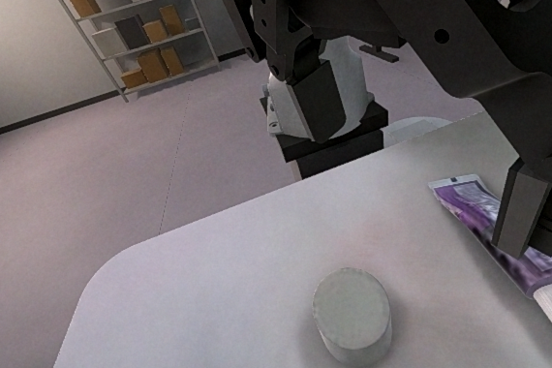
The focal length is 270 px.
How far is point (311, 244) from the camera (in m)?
0.277
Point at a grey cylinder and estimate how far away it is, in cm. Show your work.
Pixel: (364, 329)
Endpoints: (319, 331), (390, 303)
Apparent size = √((390 − 319)² + (331 − 303)²) = 76 px
Physical size ≈ 5.2 cm
Distance from the camera = focal length × physical size ÷ apparent size = 270 × 5.2 ÷ 76 = 18.5 cm
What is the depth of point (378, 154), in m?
0.365
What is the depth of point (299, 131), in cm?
39.5
